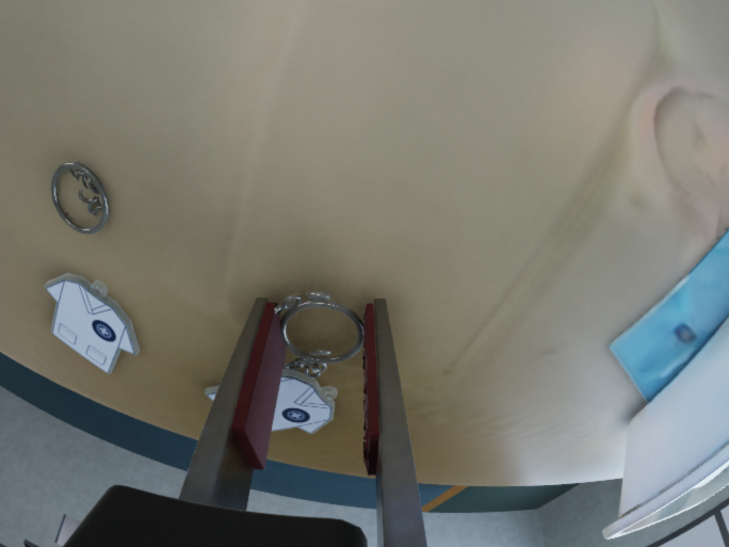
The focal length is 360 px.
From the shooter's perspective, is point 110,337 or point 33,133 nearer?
point 33,133

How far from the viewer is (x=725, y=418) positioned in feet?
0.325

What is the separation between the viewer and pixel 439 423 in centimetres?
15.8

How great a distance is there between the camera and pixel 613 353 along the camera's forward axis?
131mm

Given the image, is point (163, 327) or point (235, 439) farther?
point (163, 327)

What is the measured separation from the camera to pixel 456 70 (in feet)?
0.243

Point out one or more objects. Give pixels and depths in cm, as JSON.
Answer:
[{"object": "flat blue strip", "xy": [710, 285], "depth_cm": 11.0}, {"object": "white plastic tub", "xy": [661, 480], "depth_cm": 11.9}, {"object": "white plastic tag", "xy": [77, 307], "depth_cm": 11.3}, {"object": "key ring", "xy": [342, 308], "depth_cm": 10.0}]

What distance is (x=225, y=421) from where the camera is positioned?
6.7cm

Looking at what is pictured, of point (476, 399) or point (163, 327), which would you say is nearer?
point (163, 327)

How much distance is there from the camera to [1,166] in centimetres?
8.0

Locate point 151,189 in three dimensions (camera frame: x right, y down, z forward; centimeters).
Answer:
(-6.2, -2.4, 9.0)

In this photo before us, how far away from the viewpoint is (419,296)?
0.113 m

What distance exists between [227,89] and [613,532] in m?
0.254

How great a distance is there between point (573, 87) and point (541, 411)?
0.484 feet

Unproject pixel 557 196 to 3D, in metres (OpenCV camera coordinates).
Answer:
(0.056, -0.022, 0.092)

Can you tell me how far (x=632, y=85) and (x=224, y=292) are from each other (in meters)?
0.141

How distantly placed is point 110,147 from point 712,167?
19.9 centimetres

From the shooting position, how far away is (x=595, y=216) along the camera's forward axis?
96 mm
